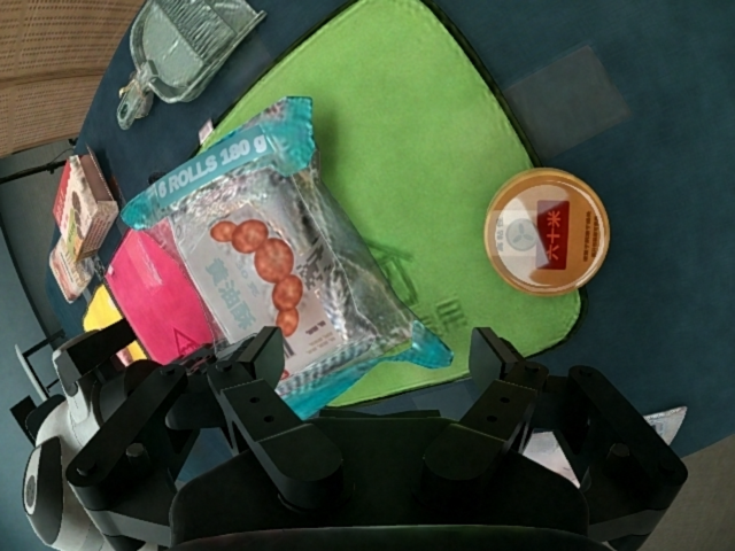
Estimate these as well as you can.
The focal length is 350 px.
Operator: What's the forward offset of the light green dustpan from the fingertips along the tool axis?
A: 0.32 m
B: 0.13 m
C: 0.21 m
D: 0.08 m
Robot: B
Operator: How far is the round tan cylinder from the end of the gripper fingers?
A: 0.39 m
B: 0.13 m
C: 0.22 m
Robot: B
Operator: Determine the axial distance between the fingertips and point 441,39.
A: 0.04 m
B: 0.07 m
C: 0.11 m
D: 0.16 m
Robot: B
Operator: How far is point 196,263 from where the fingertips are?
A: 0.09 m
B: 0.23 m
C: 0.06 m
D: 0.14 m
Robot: D
